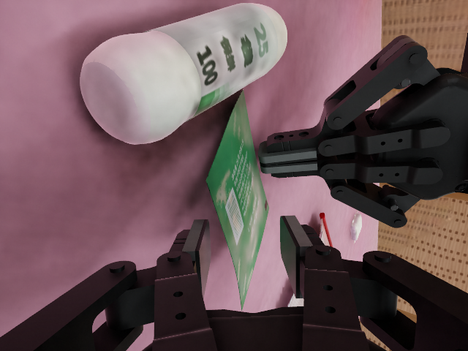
**how far do I still have to push forward to be even with the green flat packet located at (240, 186)
I need it in centimetres. Leave out the unit.**
2.4

**Work out whether, in its camera frame, the gripper shifts up or down to point straight at the green flat packet located at (240, 186).**
up

**Along the gripper's pointing direction, would the surface at (390, 131) lie beyond a 1.6 centimeters advance? Reply YES or NO.**
YES.

**Along the hand's own axes, what displacement gets it to the surface at (282, 287) in centimetres? Leave out the unit. Count right and up and forward as positive.**
(4.4, -11.7, 14.5)

**what's the in-plane offset to the surface at (390, 131) from the tool tip's line
I need it in centimetres. Leave out the unit. Count right and up as positive.**
(8.3, 4.9)

